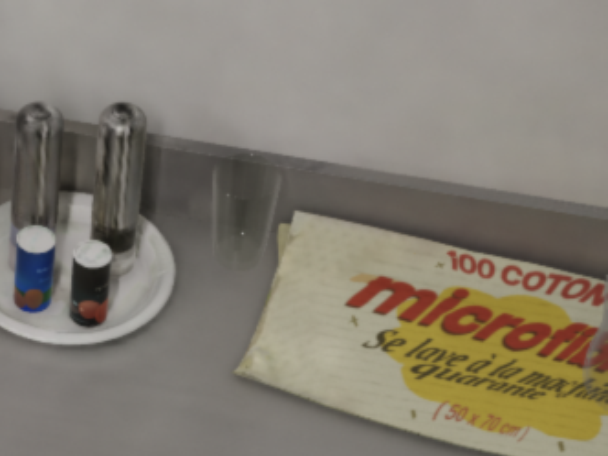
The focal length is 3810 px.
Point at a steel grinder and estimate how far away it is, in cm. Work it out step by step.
Pixel: (41, 185)
Edge pixels: (12, 185), (60, 188)
Size in pixels = sqrt((60 - 12)^2 + (188 - 185)^2) = 48 px
Actual size: about 4.9 cm
Depth = focal length * actual size / size in pixels = 3810 * 4.9 / 48 = 388.9 cm
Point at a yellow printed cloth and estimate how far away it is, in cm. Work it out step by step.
Pixel: (464, 347)
Edge pixels: (265, 302), (582, 374)
Size in pixels = sqrt((582 - 265)^2 + (374 - 302)^2) = 325 px
Actual size: about 34.0 cm
Depth = focal length * actual size / size in pixels = 3810 * 34.0 / 325 = 398.6 cm
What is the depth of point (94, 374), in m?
3.967
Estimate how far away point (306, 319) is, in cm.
402.2
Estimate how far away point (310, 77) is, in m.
3.976
